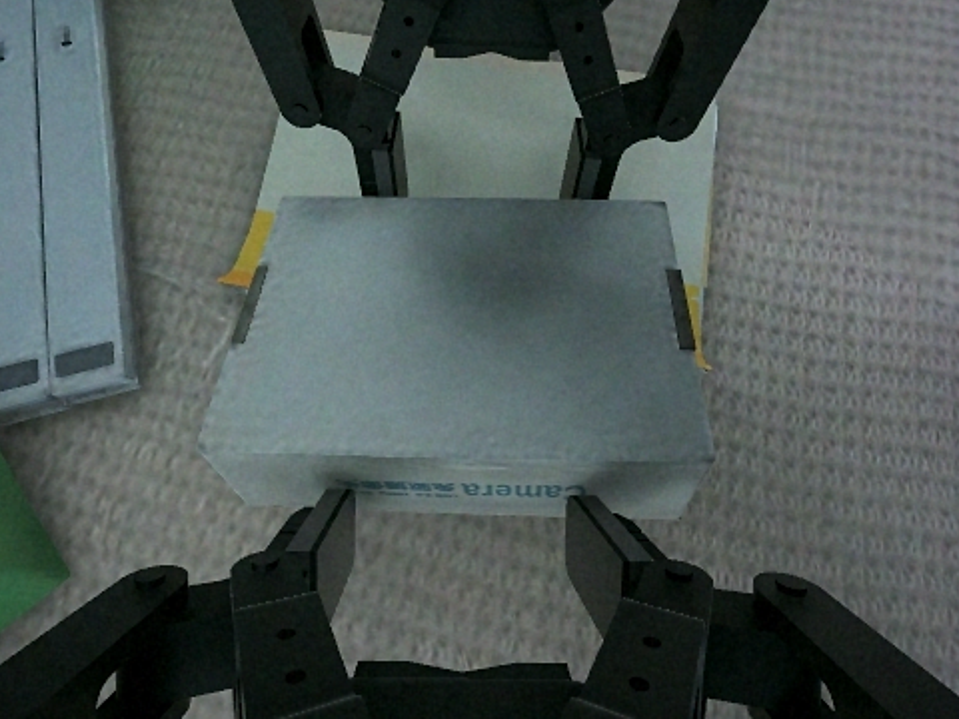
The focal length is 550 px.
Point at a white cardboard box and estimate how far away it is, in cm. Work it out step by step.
Position in the image: (414, 370)
Endpoints: (230, 347), (696, 361)
Size in the image = sqrt((696 - 230)^2 + (361 - 347)^2) = 466 px
Physical size ≈ 12.8 cm
Distance = focal length * physical size / size in the image = 550 * 12.8 / 466 = 15.1 cm
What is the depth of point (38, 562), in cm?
20.7
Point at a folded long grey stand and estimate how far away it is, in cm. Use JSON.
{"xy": [56, 60], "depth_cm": 26.9}
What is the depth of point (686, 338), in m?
0.153
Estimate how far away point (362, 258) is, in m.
0.172
